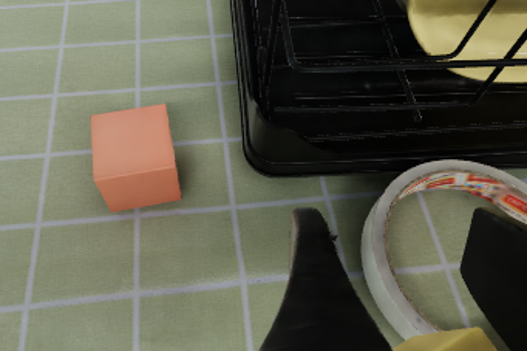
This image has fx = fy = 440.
Would the hand remain short of the black dish rack at (377, 92) following a 2 inches forward move along its axis? Answer yes or no.
yes
